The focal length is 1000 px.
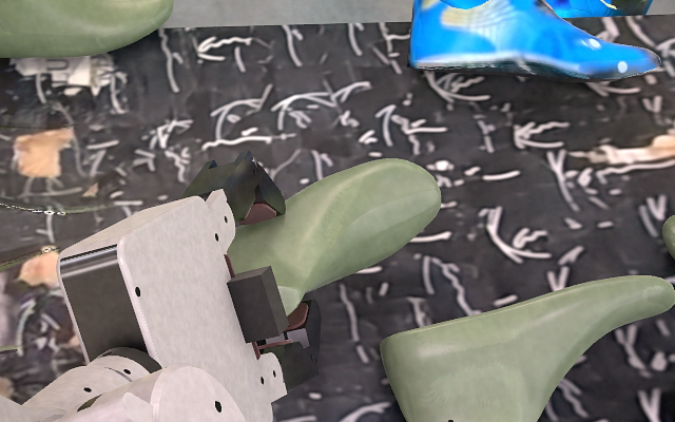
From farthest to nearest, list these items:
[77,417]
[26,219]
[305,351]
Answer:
1. [26,219]
2. [305,351]
3. [77,417]

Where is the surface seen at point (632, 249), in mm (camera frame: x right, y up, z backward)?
(265, -35, -896)

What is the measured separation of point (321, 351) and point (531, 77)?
1.261ft

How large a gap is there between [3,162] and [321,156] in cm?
27.8

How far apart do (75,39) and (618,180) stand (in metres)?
0.526

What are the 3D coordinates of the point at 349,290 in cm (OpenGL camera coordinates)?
(1.0, -6.6, -82.9)

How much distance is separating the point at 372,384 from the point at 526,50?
1.190ft

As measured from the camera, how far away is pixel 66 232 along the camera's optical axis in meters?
0.825

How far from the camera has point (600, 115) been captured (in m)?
0.994

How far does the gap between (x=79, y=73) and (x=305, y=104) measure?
0.213 m

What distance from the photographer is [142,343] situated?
1.655ft

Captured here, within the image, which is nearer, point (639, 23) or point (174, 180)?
point (174, 180)

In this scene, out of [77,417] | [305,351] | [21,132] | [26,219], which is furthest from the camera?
[21,132]

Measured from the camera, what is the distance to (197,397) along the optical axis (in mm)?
328

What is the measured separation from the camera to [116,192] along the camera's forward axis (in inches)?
33.73

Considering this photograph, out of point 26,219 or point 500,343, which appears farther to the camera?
point 26,219

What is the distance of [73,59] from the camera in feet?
3.094

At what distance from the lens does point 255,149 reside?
35.71 inches

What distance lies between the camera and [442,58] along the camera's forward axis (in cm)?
94.8

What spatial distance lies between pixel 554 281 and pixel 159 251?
0.434m

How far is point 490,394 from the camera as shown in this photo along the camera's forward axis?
0.741 meters

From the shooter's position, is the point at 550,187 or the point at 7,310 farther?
the point at 550,187

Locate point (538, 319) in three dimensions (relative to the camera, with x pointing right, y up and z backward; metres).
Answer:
(0.151, -0.081, -0.751)
